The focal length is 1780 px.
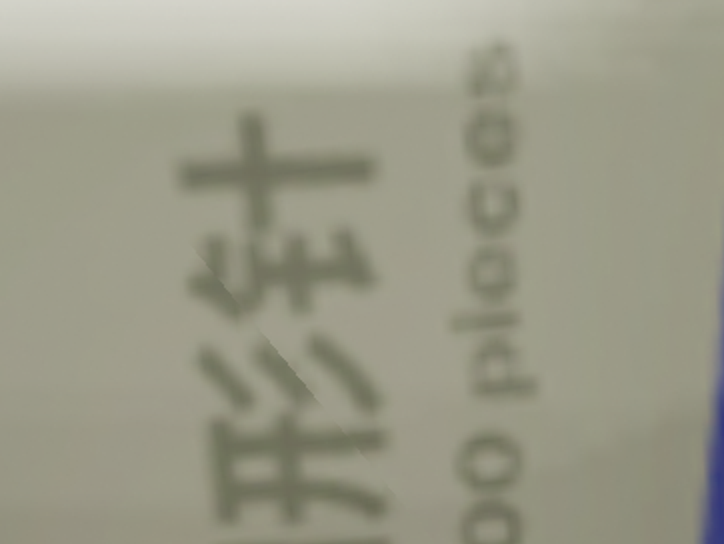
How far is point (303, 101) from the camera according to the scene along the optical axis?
0.189 ft

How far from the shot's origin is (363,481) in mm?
62

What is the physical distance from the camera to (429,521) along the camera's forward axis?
0.062 m

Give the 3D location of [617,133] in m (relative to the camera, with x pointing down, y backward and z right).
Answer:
(-0.005, -0.058, 0.008)

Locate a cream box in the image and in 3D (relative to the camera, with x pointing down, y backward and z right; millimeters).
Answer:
[395, 329], at (2, -60, 1)

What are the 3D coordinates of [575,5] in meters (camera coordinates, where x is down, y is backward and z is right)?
(-0.008, -0.057, 0.007)

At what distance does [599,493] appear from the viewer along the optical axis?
0.204 feet

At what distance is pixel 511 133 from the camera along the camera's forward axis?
5.8cm

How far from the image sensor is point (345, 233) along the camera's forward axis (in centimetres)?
5.9

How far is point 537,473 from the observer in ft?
0.203

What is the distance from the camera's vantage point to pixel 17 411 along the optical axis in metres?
0.061
